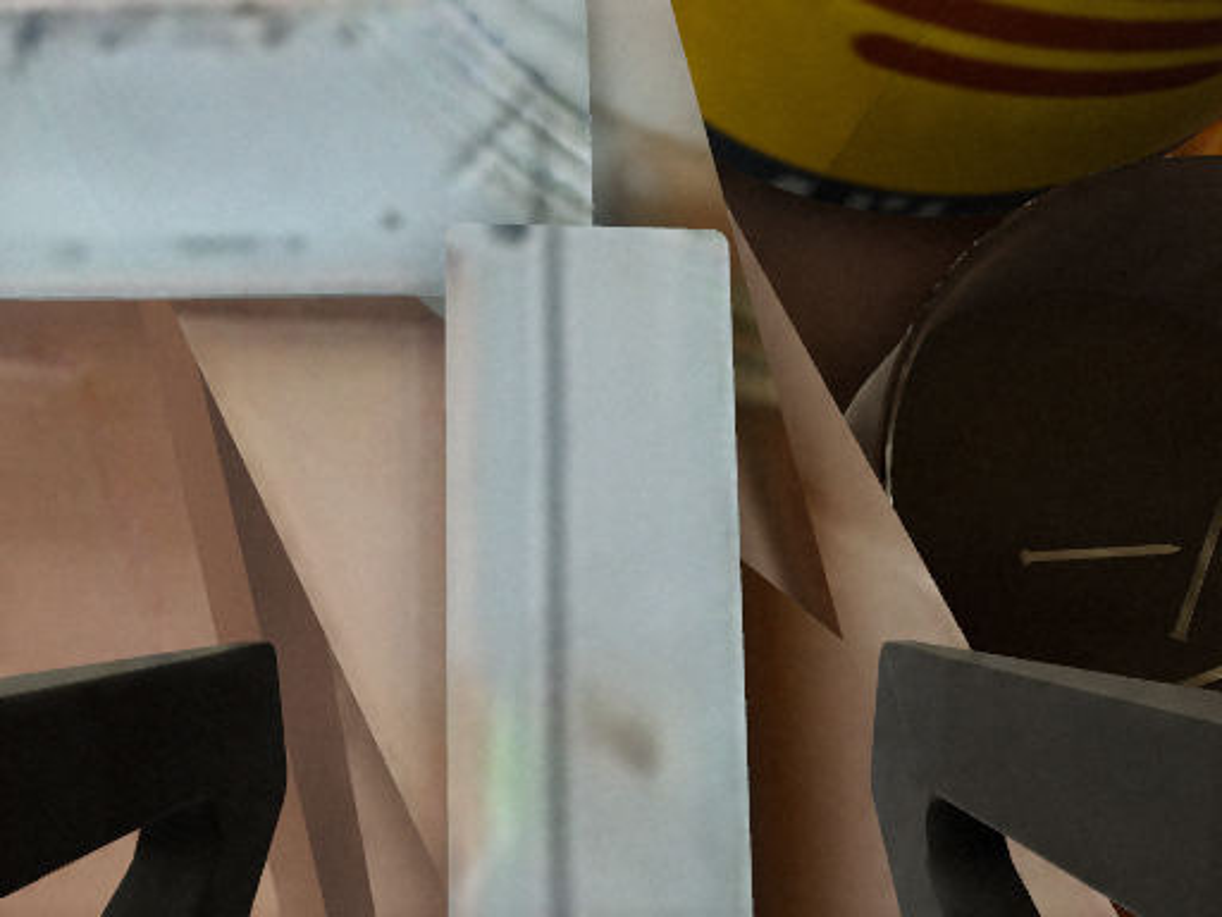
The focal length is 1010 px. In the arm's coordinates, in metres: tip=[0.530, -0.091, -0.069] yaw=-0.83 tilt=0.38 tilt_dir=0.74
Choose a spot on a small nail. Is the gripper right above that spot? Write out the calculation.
Small nail: pixel (1194, 586)
Where the gripper would land: (584, 688)
Gap right in the picture ≈ 0.107 m
Gap up in the picture ≈ 0.009 m
Picture right, in the arm's axes = (cos(yaw), sin(yaw)) = (cos(-0.83), sin(-0.83)) = (0.675, -0.738)
Picture up, in the arm's axes = (-sin(yaw), cos(yaw)) = (0.738, 0.675)
Move = gap right * picture right + gap up * picture up = 0.107 * (0.675, -0.738) + 0.009 * (0.738, 0.675) = (0.079, -0.073) m
Goal = tip + move = (0.530, -0.091) + (0.079, -0.073) = (0.609, -0.164) m
Distance to move = sqrt(0.079^2 + (-0.073)^2) = 0.108 m
Lined up (within 0.02 m)? 0.108 >= 0.02, so no
